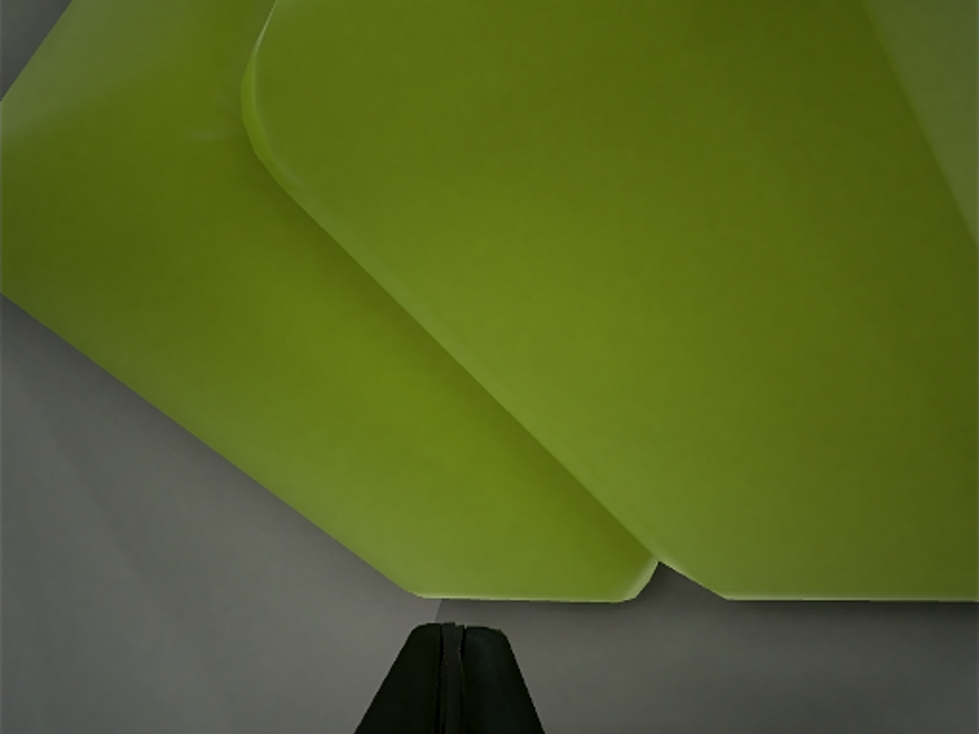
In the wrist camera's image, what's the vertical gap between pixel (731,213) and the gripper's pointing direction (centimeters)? 2.5 centimetres up.
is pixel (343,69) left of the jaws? Yes.
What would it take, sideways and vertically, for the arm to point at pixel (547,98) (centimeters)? 0.8 centimetres to the right / 3.6 centimetres up.
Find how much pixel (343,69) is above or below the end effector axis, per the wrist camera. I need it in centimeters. 3.5 centimetres up.
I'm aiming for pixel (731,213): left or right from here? Right.
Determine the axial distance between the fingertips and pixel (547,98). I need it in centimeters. About 3.6 centimetres.
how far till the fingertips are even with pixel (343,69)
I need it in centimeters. About 4.7 centimetres.
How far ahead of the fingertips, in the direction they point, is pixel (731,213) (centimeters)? About 3.6 centimetres.
